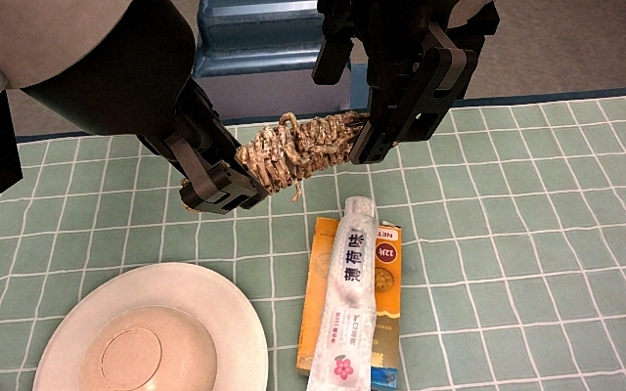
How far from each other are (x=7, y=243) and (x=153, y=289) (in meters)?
0.182

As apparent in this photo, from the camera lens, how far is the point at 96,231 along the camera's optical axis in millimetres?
478

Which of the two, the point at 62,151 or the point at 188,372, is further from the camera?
the point at 62,151

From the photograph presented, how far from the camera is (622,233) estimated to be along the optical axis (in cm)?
46.2

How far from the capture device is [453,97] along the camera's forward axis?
230 mm

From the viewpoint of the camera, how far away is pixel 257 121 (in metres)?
0.564

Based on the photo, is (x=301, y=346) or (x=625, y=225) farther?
(x=625, y=225)

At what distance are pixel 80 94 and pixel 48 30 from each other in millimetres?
35

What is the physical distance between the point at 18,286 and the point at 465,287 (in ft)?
1.488

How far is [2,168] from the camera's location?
17.3 centimetres

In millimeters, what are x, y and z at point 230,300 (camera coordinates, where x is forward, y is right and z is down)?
(422, -80, 102)

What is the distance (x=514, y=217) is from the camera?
475mm

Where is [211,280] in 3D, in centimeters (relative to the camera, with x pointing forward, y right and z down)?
(43.1, -10.0, 8.4)

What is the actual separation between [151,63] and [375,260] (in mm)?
298

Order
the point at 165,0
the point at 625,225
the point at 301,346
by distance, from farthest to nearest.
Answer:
the point at 625,225, the point at 301,346, the point at 165,0

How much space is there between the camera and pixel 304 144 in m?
0.323

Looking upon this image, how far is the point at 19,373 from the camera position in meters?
0.400
